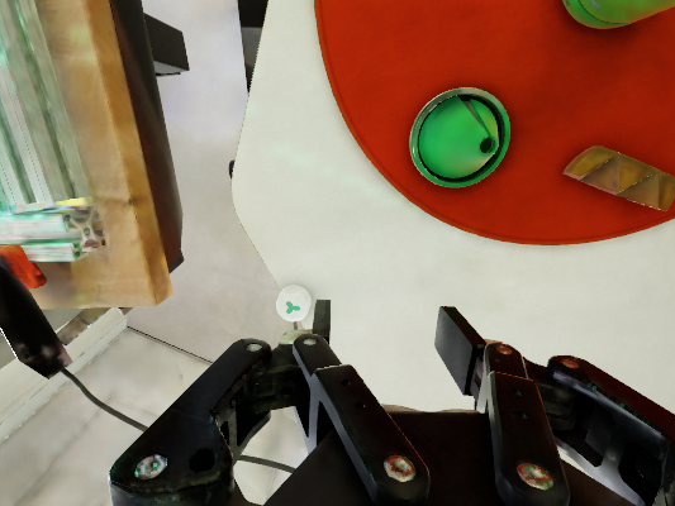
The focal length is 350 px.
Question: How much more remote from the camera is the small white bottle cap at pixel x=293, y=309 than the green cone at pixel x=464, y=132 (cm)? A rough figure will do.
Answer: Just about 10 cm.

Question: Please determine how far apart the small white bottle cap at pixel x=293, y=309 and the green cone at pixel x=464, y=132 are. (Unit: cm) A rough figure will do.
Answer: Roughly 20 cm.

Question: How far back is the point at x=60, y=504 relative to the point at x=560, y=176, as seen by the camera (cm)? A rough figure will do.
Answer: Around 46 cm, I think.

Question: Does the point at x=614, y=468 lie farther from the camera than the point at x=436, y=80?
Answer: nope

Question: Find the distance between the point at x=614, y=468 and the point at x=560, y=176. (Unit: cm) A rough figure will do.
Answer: That's roughly 23 cm.

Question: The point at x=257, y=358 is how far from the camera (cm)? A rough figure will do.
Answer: That's 11 cm.

